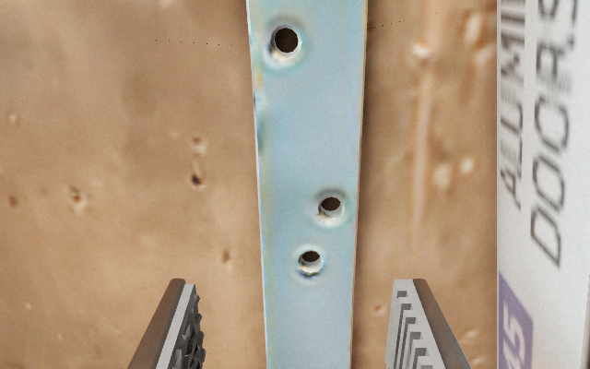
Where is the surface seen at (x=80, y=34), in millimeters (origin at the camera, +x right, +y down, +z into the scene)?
(-50, -35, 106)

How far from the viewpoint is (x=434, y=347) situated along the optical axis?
0.271 feet

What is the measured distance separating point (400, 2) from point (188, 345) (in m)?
0.087

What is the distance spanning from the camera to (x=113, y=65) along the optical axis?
0.356 ft

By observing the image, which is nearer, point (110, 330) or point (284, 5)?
point (284, 5)

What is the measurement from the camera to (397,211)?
0.406 ft

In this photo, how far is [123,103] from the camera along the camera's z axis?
0.112m

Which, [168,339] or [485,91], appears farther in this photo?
[485,91]

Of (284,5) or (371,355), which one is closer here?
(284,5)

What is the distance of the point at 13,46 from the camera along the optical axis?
0.107 metres

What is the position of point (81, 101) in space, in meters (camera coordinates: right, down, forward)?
(-0.053, -0.021, 0.112)

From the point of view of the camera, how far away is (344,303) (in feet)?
0.429

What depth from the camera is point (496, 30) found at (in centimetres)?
10.4

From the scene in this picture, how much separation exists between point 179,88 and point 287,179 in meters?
0.035

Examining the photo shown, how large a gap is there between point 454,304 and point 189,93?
9.7cm

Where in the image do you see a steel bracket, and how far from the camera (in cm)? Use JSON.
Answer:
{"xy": [324, 131], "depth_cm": 11.0}

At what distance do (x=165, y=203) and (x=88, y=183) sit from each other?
0.068ft

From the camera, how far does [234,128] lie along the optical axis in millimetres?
115
